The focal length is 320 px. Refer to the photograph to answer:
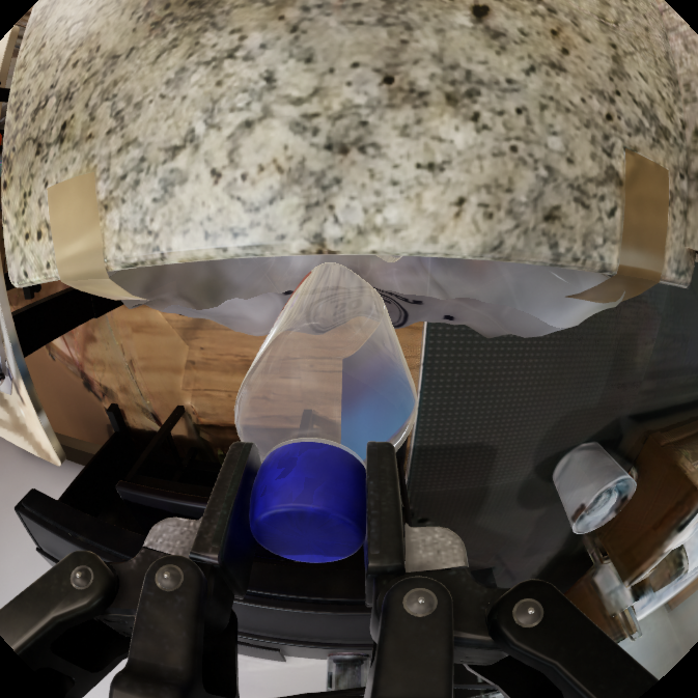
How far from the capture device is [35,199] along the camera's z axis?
4.52 inches

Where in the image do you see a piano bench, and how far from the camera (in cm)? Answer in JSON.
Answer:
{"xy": [172, 498], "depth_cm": 76.7}

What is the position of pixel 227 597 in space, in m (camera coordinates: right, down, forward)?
(-0.026, 0.053, 0.050)

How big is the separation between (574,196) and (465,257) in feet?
0.22

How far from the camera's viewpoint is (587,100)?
92 mm

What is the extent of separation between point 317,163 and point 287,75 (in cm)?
4.6

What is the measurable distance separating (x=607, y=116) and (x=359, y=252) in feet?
0.52

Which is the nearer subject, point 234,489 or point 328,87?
point 234,489

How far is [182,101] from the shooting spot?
0.10 meters

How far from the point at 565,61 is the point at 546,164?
65mm

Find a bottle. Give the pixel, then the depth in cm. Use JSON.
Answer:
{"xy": [329, 352], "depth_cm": 9.4}

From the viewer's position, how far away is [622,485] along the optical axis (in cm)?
109.9

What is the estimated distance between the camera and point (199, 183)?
0.12 metres

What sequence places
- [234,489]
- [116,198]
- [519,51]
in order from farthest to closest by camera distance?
[116,198] > [519,51] > [234,489]

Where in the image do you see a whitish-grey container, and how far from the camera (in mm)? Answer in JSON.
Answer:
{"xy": [591, 489], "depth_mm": 1038}

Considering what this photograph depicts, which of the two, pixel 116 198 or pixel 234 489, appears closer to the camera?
pixel 234 489

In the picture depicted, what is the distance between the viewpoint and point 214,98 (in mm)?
102

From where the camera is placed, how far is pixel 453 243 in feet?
0.42

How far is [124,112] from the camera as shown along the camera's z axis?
0.10 m

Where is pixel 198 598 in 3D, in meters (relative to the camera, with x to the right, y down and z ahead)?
(-0.025, 0.042, 0.038)
